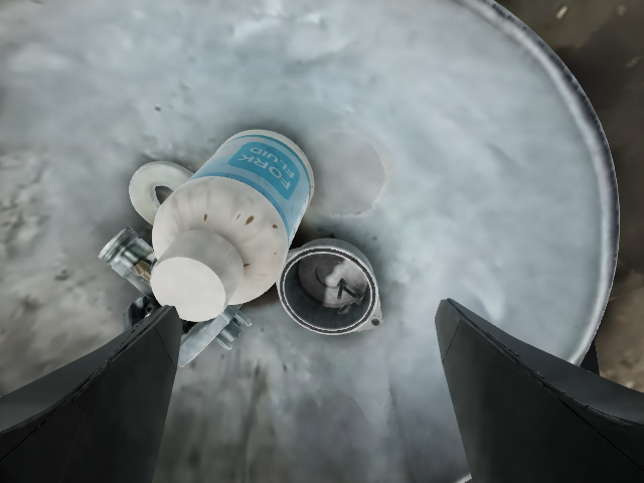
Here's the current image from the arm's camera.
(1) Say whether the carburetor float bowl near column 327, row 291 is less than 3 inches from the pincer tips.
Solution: No
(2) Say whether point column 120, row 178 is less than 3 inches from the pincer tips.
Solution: No
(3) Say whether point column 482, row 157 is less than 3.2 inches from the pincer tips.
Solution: No
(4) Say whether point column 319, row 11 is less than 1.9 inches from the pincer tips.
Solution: No
